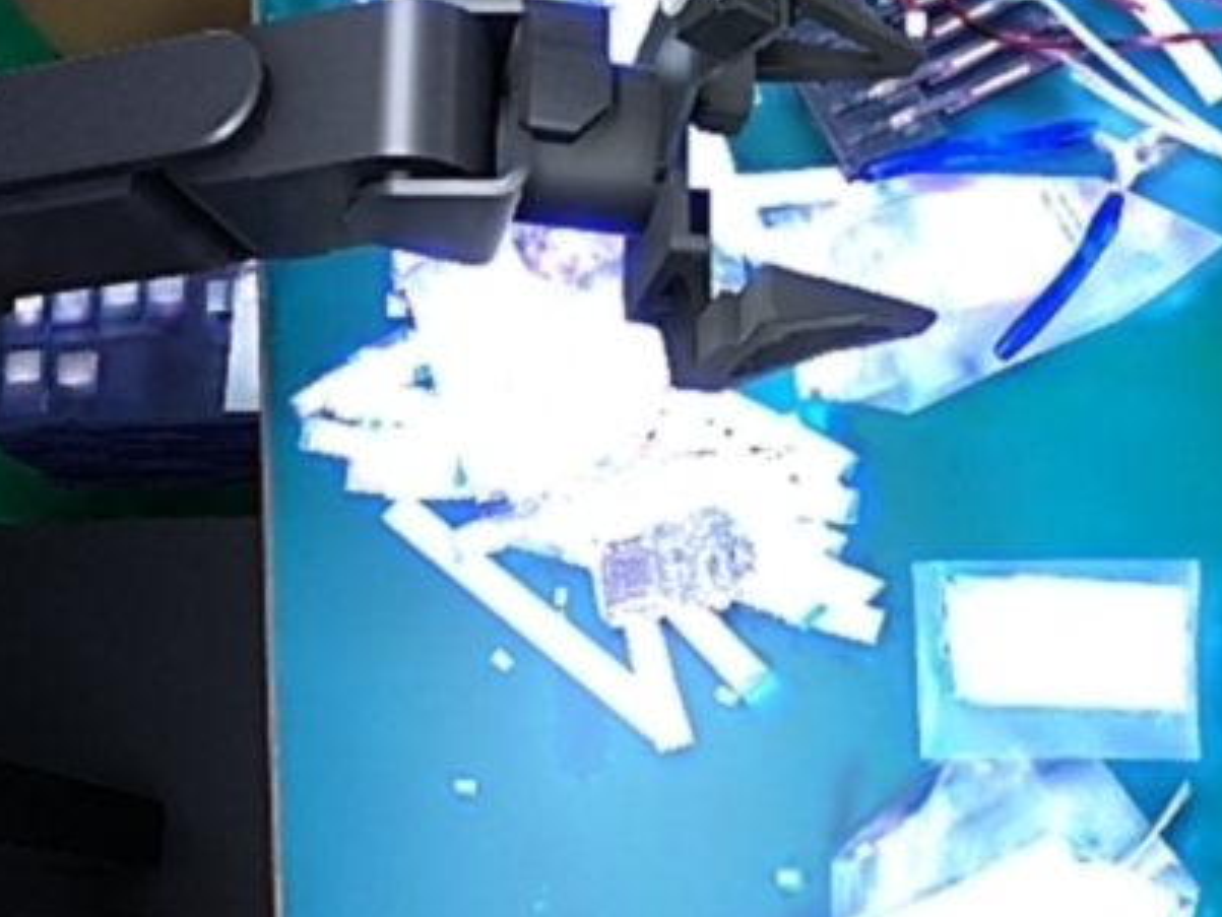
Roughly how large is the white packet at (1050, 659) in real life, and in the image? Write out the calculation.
Actual size ≈ 10.1 cm
Edges: (918, 659), (1193, 659)
Size in pixels = 1193 - 918 = 275 px
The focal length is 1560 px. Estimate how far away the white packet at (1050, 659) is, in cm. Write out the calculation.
Distance from the camera = focal length × actual size / size in pixels = 1560 × 10.1 / 275 = 57.3 cm
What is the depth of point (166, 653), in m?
1.242
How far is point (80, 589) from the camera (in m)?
1.266
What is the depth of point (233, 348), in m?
1.363
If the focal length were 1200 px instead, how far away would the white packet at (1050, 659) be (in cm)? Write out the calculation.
Distance from the camera = focal length × actual size / size in pixels = 1200 × 10.1 / 275 = 44.1 cm
